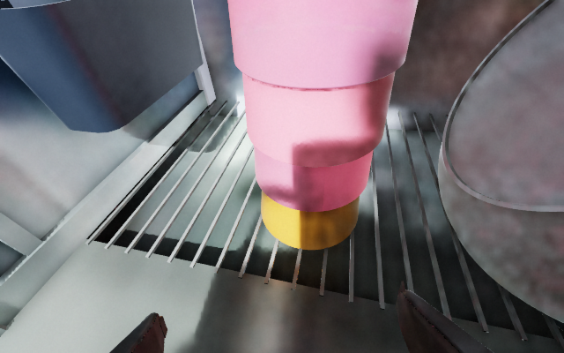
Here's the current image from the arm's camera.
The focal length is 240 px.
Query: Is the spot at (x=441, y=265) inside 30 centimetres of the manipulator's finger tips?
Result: Yes
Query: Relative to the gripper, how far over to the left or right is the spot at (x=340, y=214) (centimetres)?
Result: Right: 3.9 centimetres
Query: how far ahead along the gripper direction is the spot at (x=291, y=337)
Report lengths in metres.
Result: Around 0.018 metres
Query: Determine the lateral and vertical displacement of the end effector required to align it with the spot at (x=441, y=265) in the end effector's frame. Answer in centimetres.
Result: Right: 12.5 centimetres, down: 5.1 centimetres
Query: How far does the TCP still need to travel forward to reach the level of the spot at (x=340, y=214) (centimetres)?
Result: Around 6.2 centimetres
